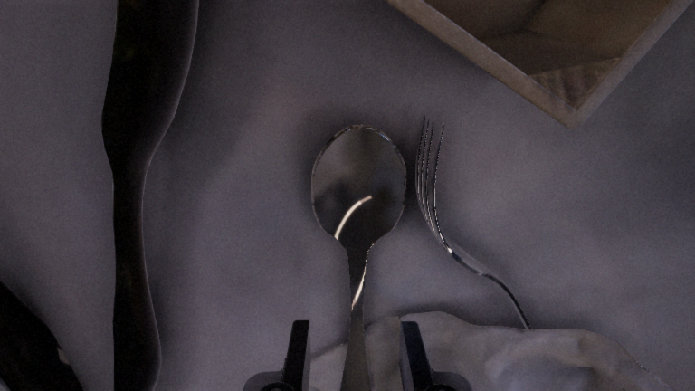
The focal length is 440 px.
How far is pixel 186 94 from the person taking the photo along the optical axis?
165 millimetres

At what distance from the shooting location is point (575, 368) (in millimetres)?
208

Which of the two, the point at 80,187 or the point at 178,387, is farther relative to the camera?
the point at 178,387

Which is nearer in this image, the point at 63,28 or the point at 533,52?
the point at 533,52

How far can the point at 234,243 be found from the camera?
0.640 ft

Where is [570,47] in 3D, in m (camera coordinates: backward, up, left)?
(-0.116, 0.039, -0.059)

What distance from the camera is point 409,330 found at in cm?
16.6

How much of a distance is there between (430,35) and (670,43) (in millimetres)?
87

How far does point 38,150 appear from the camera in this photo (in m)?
0.174

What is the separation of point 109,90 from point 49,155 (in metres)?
0.075

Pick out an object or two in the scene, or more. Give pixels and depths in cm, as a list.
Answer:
- silver fork (457, 252): 18.2 cm
- silver spoon (353, 177): 17.6 cm

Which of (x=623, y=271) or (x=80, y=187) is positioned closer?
(x=80, y=187)

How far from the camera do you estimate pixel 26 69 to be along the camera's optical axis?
160mm

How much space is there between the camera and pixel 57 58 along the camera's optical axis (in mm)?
158

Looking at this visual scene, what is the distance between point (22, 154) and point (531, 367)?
23.7 cm

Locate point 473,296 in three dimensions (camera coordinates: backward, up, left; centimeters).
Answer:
(-21.0, -4.8, -6.0)

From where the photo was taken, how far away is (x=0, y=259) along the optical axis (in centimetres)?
19.8

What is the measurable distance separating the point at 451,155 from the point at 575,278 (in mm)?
90
